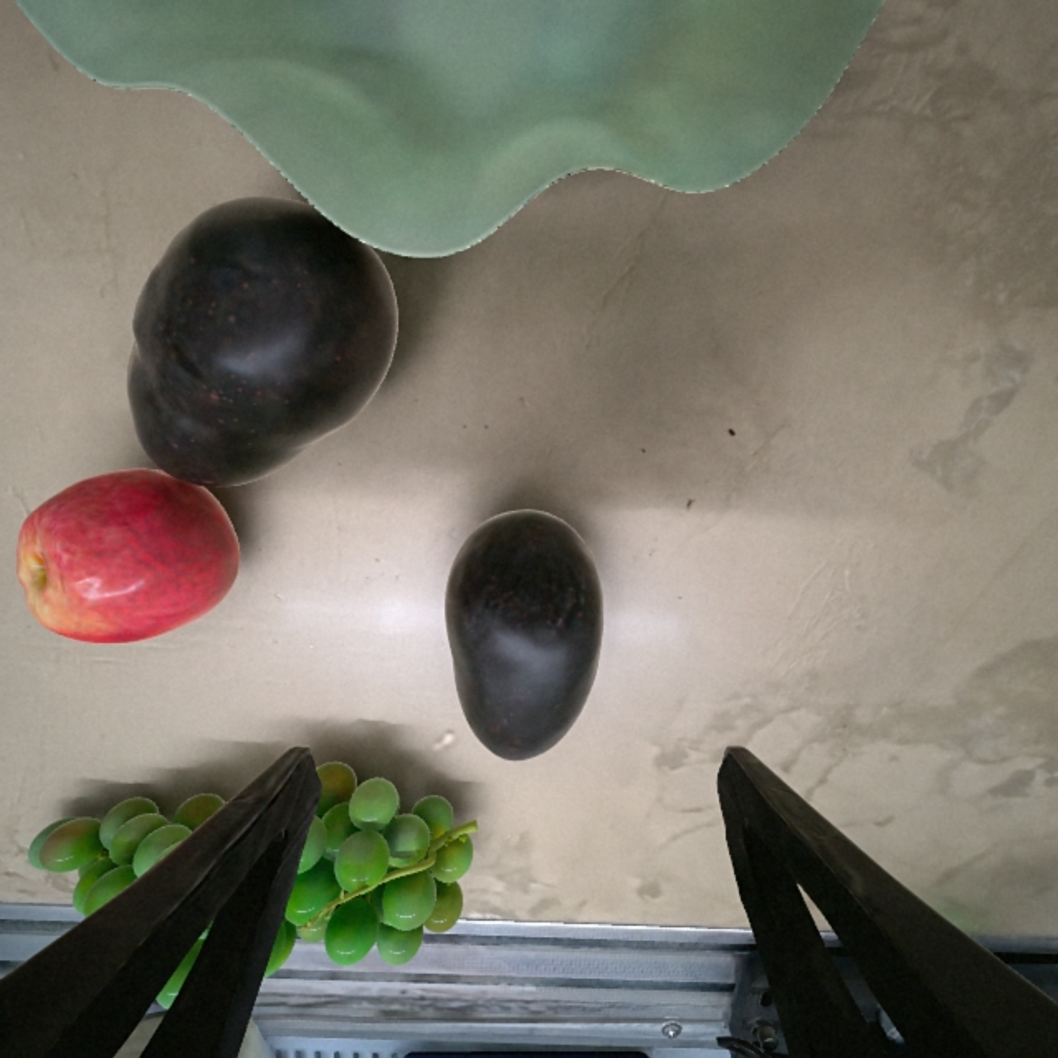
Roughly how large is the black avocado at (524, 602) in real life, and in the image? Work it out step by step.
True size ≈ 8.5 cm
Edges: (524, 509), (524, 760)
Size in pixels = 760 − 509 = 251 px
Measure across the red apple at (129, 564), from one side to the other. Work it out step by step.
True size ≈ 5.3 cm
Edges: (101, 474), (152, 637)
Size in pixels = √((152 − 101)² + (637 − 474)²) = 171 px
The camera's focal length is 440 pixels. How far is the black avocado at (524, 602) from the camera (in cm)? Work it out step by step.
Distance = focal length × true size / size in pixels = 440 × 8.5 / 251 = 14.9 cm
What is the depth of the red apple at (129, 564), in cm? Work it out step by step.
Distance = focal length × true size / size in pixels = 440 × 5.3 / 171 = 13.6 cm
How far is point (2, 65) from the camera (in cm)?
13.7
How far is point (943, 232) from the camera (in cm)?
15.2
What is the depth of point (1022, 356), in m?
0.163
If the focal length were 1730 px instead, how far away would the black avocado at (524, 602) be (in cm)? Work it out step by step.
Distance = focal length × true size / size in pixels = 1730 × 8.5 / 251 = 58.6 cm
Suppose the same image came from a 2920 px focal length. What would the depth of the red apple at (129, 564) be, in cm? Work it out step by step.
Distance = focal length × true size / size in pixels = 2920 × 5.3 / 171 = 90.5 cm
